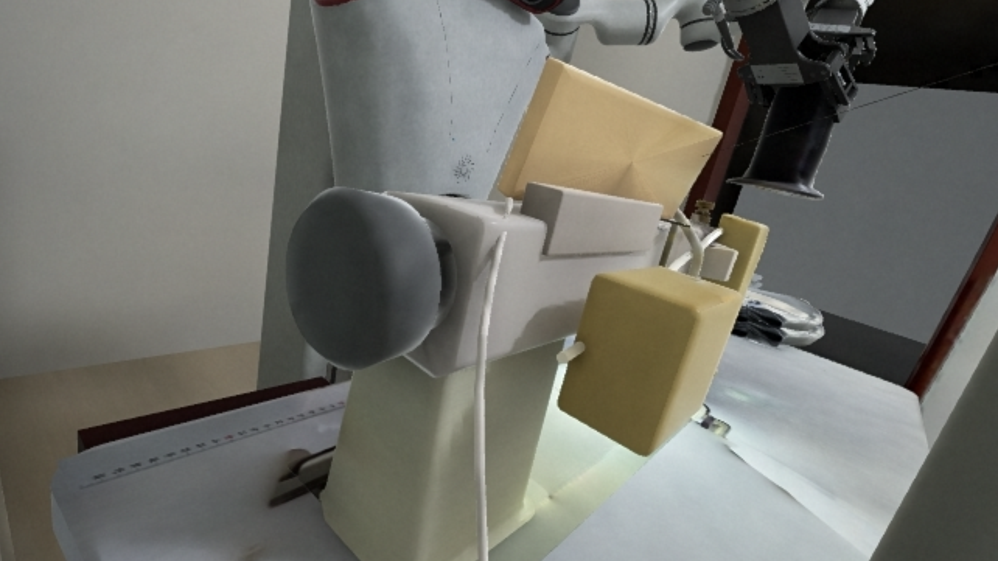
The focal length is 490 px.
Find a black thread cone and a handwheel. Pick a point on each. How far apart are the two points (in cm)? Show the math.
Black thread cone: pixel (798, 159), depth ≈ 48.0 cm
Handwheel: pixel (350, 241), depth ≈ 19.8 cm
Offset across the image ≈ 38.0 cm
Depth offset = 48.0 - 19.8 = 28.2 cm
Distance = √(offset across the image² + depth offset²) = √(38.0² + 28.2²) = 47.3 cm
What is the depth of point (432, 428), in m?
0.257
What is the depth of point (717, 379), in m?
0.718
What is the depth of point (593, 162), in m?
0.294
